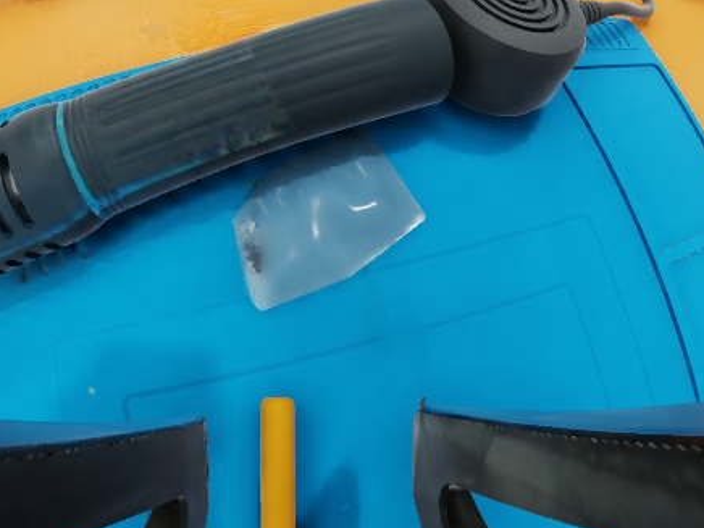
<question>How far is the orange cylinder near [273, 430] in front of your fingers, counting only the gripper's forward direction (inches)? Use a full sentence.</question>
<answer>The axial distance from the jaws to the orange cylinder near [273, 430] is 0.9 in.</answer>
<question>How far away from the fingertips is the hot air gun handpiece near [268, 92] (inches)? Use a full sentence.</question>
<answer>Distance from the claw tips to the hot air gun handpiece near [268, 92] is estimated at 3.1 in.</answer>
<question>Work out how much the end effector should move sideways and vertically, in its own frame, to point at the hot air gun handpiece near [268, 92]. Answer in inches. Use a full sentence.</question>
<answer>To center the hot air gun handpiece near [268, 92] on the tool axis, the gripper moves 0.4 in left and 2.7 in up.</answer>
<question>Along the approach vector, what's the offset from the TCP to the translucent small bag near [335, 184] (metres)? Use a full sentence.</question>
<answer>The approach depth from the fingertips to the translucent small bag near [335, 184] is about 0.054 m.</answer>
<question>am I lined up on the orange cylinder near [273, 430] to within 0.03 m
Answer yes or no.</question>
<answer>Yes.</answer>
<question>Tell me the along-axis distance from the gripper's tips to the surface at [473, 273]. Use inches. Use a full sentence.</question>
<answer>For the fingertips to be even with the surface at [473, 273], the arm must advance 1.9 in.</answer>
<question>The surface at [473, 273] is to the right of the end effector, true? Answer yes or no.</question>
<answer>Yes.</answer>
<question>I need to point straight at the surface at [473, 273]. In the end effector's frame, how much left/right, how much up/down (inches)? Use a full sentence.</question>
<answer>To line the gripper up with the surface at [473, 273] in its own frame, it should move 1.8 in right and 1.0 in up.</answer>
